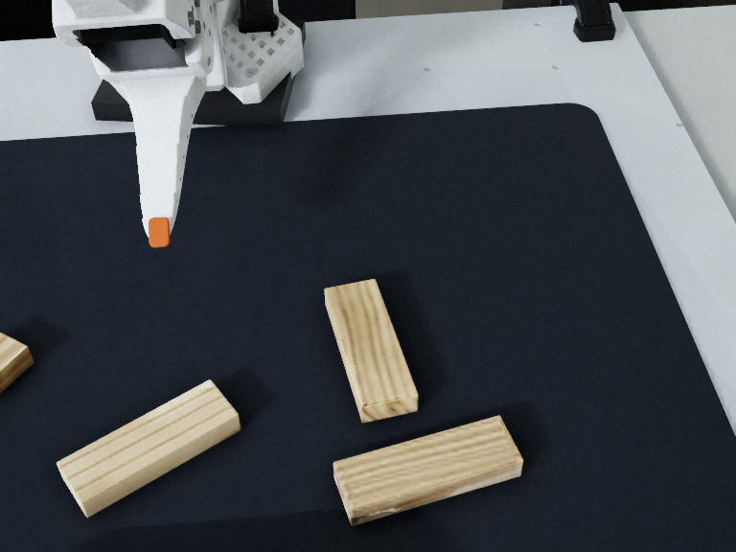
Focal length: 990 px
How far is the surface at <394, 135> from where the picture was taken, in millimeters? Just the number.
503
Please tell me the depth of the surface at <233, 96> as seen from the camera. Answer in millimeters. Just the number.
515
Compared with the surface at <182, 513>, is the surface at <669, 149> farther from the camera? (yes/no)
yes
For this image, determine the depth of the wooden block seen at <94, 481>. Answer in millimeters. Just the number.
346
